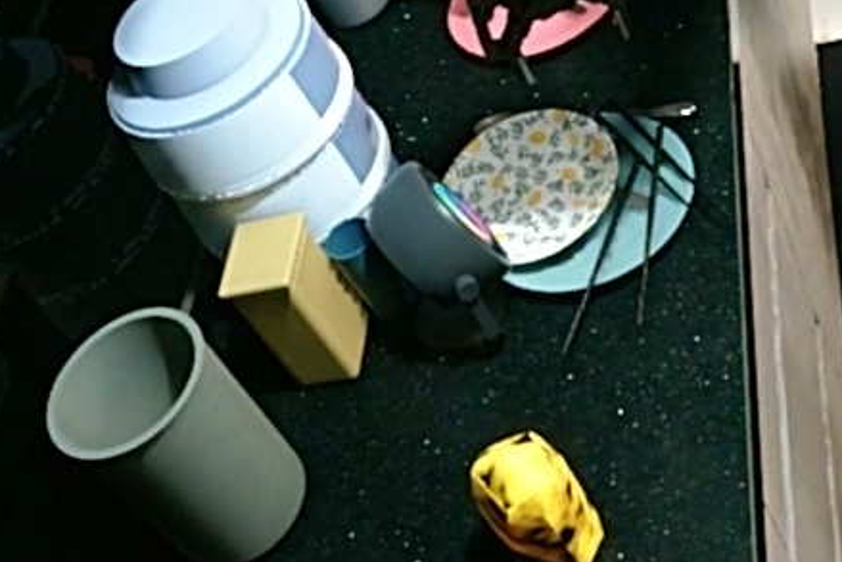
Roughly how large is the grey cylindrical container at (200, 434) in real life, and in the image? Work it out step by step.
Actual size ≈ 25.8 cm
Edges: (84, 342), (280, 538)
Size in the image = √((280 − 84)² + (538 − 342)²) = 277 px
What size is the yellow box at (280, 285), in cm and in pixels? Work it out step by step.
Actual size ≈ 18.9 cm
Edges: (242, 224), (341, 381)
Size in the image = √((341 − 242)² + (381 − 224)²) = 186 px
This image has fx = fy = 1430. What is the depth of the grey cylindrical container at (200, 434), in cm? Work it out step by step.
Depth = focal length × actual size ÷ size in the image = 1430 × 25.8 ÷ 277 = 133.2 cm
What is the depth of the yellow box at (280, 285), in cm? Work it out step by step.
Depth = focal length × actual size ÷ size in the image = 1430 × 18.9 ÷ 186 = 145.3 cm
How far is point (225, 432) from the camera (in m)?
1.254
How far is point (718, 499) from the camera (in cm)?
120.2
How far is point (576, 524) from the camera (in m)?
1.174
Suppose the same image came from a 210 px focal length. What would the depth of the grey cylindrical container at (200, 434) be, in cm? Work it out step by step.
Depth = focal length × actual size ÷ size in the image = 210 × 25.8 ÷ 277 = 19.6 cm
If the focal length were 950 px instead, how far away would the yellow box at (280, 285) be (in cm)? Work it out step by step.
Depth = focal length × actual size ÷ size in the image = 950 × 18.9 ÷ 186 = 96.5 cm
